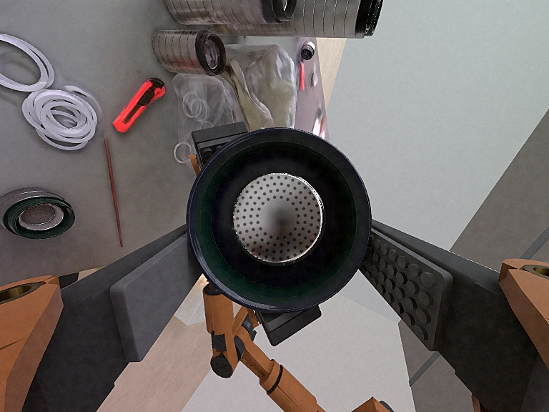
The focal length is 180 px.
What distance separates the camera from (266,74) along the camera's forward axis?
45.1cm

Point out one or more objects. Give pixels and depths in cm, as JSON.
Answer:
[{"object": "red box cutter", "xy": [126, 117], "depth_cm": 35.1}]

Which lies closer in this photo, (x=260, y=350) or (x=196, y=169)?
(x=196, y=169)

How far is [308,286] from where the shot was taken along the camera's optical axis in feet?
0.241

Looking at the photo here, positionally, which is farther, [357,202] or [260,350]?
[260,350]

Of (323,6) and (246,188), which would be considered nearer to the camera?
(246,188)

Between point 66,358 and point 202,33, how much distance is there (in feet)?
1.476

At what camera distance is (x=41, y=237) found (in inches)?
10.53

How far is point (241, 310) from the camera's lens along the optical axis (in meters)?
0.511

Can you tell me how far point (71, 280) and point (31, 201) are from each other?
1.811 ft

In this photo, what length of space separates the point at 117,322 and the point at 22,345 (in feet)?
0.079

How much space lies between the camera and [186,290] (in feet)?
0.210

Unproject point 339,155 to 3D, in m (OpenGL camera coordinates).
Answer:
(0.024, 0.019, -0.066)

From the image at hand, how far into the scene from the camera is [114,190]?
1.227ft

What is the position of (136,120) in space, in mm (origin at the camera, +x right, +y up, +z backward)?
(-286, 177, -367)

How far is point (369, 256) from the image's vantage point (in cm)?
6.7

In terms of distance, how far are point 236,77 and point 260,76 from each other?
0.345 feet

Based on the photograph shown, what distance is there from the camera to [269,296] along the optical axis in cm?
7.0
